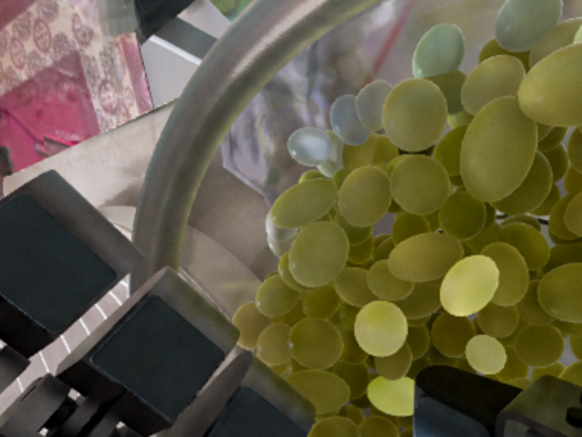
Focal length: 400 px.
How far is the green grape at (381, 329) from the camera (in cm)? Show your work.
Physical size ≈ 1.9 cm
Opposite edges: (381, 301), (381, 356)
Apparent size = 356 − 301 = 55 px
Distance from the camera = focal length × physical size / apparent size = 400 × 1.9 / 55 = 13.8 cm
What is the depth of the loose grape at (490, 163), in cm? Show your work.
Physical size ≈ 2.6 cm
Opposite edges: (474, 197), (519, 107)
Apparent size = √((519 − 474)² + (197 − 107)²) = 101 px
Distance from the camera = focal length × physical size / apparent size = 400 × 2.6 / 101 = 10.3 cm
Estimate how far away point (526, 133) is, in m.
0.100
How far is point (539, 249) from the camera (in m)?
0.130
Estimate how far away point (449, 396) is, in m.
0.097
